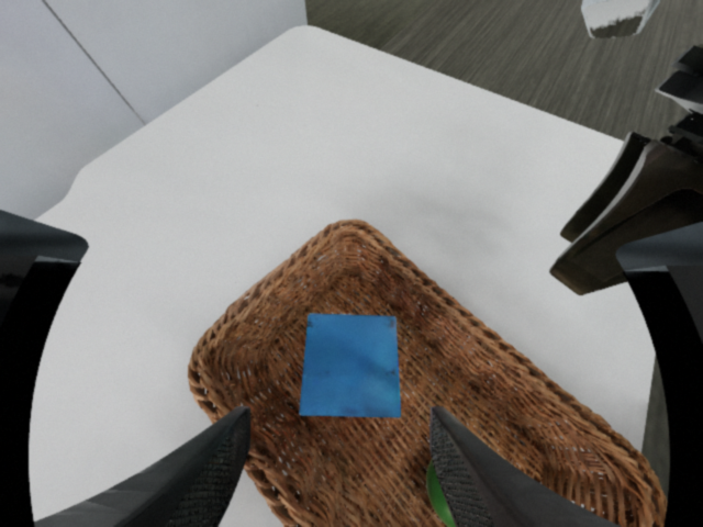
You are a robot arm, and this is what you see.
1. Which one's nearer, the blue cube at 338,357 or pixel 168,123?
blue cube at 338,357
2. I'm trying to tell which is farther from the camera, pixel 602,244 or pixel 506,126.
pixel 506,126
3. Let me know whether pixel 133,82 is farther from the camera than 20 cm.
yes
4. What's the 3D distance pixel 506,126 to the blue cube at 338,357? (Unit: centimetres) A rough figure will do.
44
5. For my depth test, please say which of pixel 370,52 and pixel 644,175 is the farther object.
pixel 370,52
